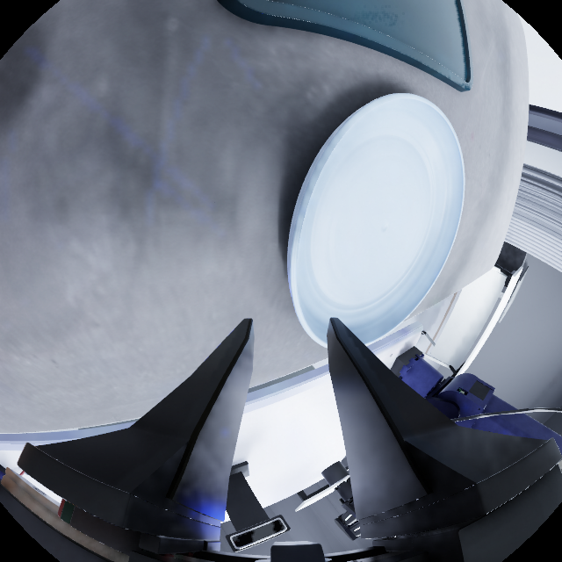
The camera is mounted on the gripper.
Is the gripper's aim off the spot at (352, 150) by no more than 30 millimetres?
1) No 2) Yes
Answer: 1)
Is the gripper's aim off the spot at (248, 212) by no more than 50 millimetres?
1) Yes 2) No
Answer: 1)
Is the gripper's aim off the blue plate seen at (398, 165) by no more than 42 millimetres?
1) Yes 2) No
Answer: 2)
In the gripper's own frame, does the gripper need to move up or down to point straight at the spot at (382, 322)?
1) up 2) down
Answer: 2)
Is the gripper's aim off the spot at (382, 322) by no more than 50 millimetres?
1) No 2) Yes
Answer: 1)
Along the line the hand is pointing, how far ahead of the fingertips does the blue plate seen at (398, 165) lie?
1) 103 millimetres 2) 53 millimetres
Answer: 1)
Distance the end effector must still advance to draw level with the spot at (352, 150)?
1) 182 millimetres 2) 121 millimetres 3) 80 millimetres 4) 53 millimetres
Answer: 3)
